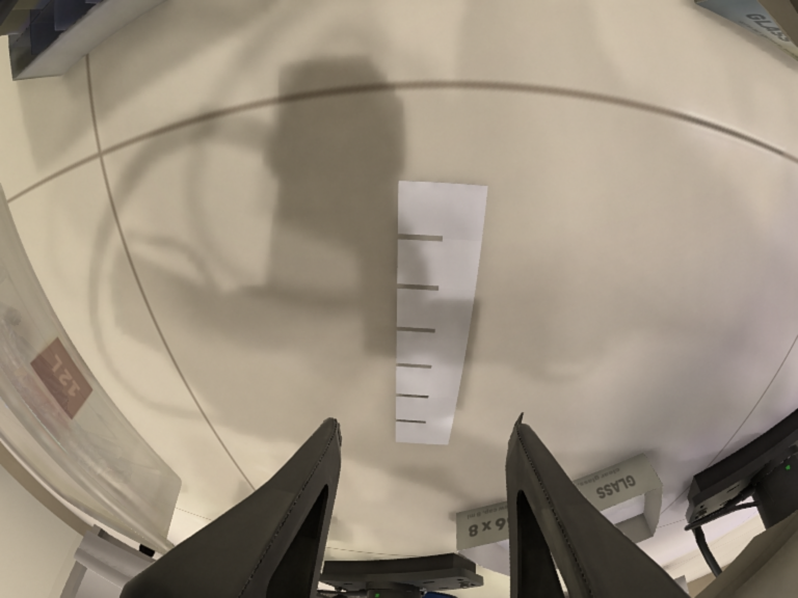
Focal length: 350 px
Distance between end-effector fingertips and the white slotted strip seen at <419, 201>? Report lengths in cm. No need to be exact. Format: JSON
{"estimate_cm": 7}

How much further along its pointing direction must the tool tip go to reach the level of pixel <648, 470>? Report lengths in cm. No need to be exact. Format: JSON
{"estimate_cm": 4}

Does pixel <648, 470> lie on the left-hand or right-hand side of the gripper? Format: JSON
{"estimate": "right"}

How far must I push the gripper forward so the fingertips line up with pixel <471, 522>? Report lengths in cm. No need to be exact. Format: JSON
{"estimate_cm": 4}

